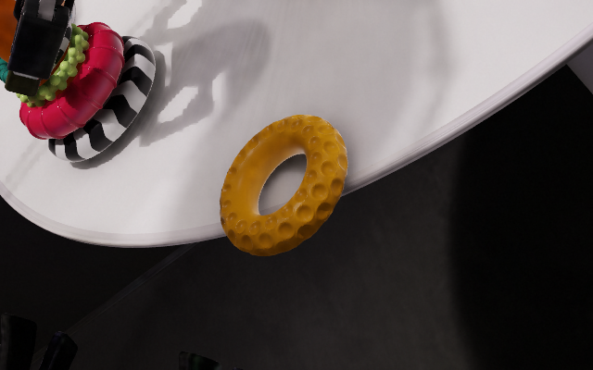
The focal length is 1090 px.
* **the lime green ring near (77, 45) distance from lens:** 2.5 feet
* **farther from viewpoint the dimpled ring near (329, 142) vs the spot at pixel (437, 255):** the spot at pixel (437, 255)
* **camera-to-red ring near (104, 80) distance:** 2.5 feet
